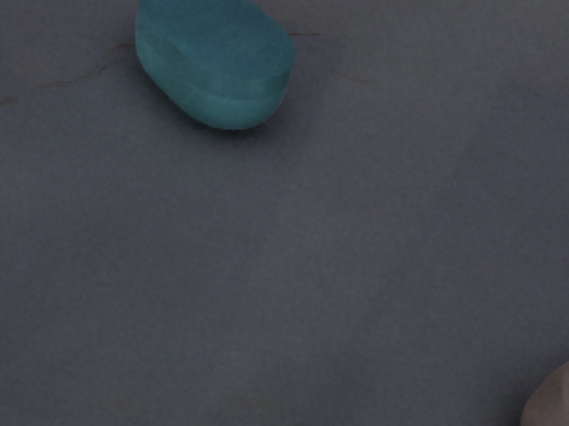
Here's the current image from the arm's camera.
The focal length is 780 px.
pixel x=523, y=158 distance from viewpoint = 30 cm.
camera range to the blue charging case at x=208, y=21 = 25 cm.
farther item, pixel x=540, y=325 vs pixel x=117, y=310 = Pixel x=540, y=325.
distance from pixel x=191, y=308 to the blue charging case at x=208, y=21 = 10 cm.
